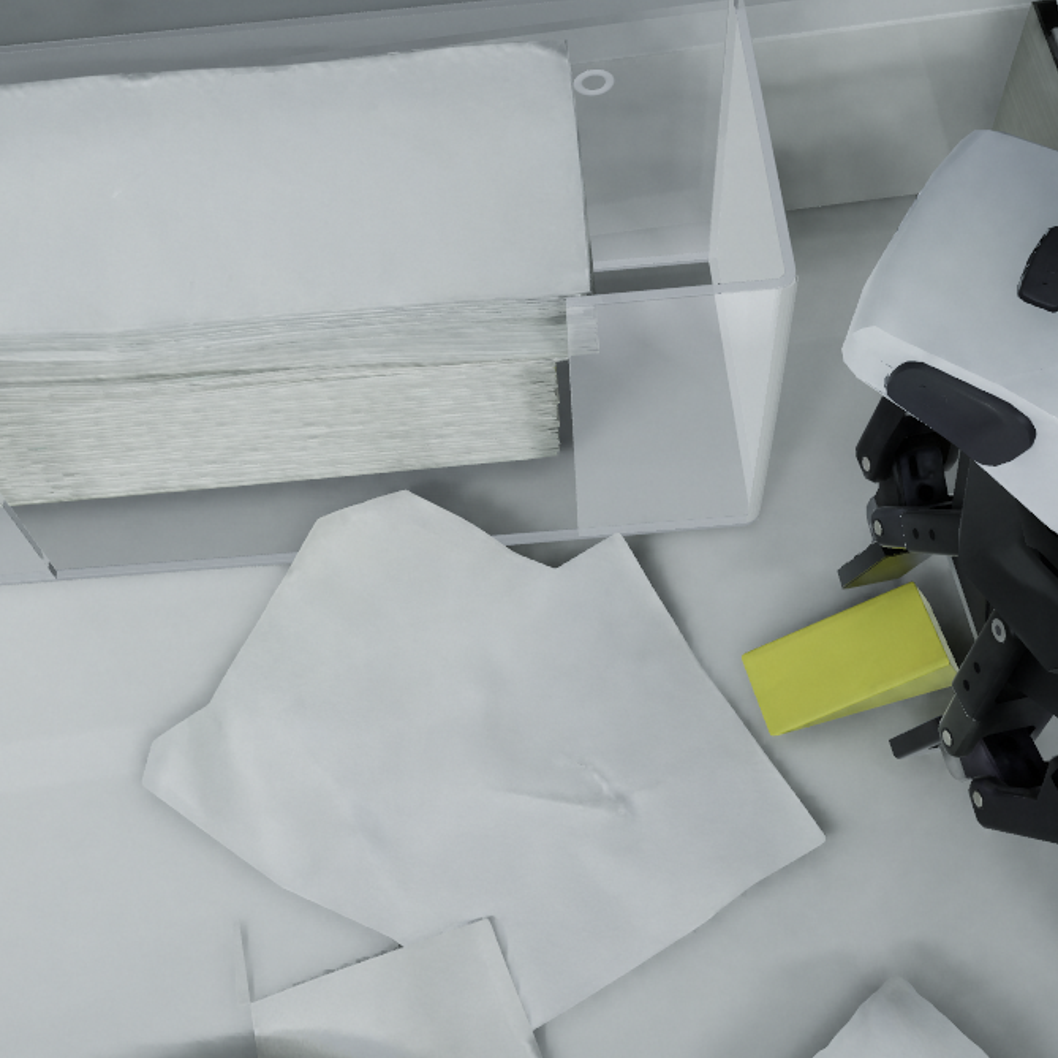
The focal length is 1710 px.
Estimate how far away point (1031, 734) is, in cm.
48.4
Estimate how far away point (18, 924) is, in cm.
53.7
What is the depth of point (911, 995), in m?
0.489
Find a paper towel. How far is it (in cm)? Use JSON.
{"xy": [451, 767], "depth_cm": 55.1}
